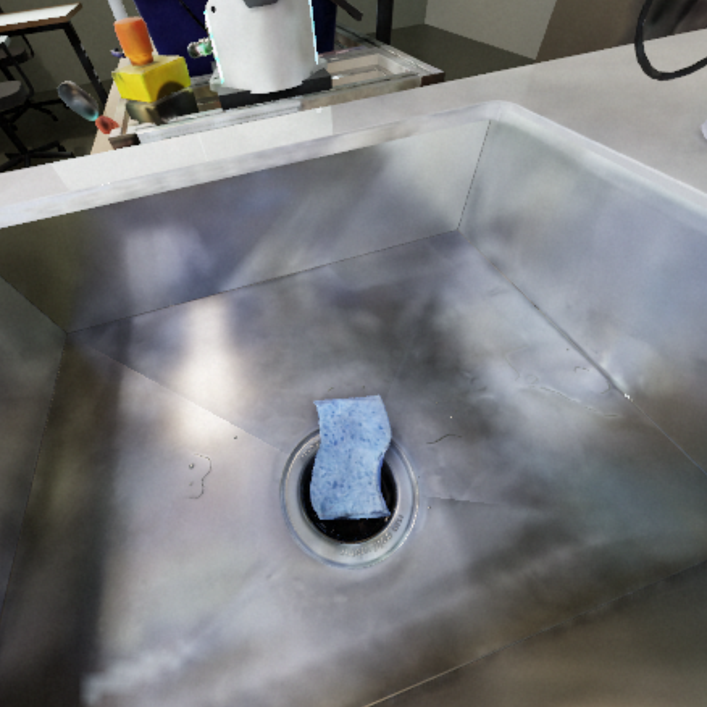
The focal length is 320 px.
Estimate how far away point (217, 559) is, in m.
0.257
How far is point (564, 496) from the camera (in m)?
0.263
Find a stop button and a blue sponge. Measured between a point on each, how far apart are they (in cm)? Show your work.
Stop button: at (165, 102), depth: about 45.1 cm
Blue sponge: at (362, 438), depth: about 28.9 cm
Difference in the image plane: about 50.8 cm
Depth difference = 45.1 - 28.9 = 16.2 cm
Total distance = sqrt(difference in the image plane^2 + depth difference^2) = sqrt(50.8^2 + 16.2^2) = 53.3 cm
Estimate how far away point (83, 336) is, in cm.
40.1
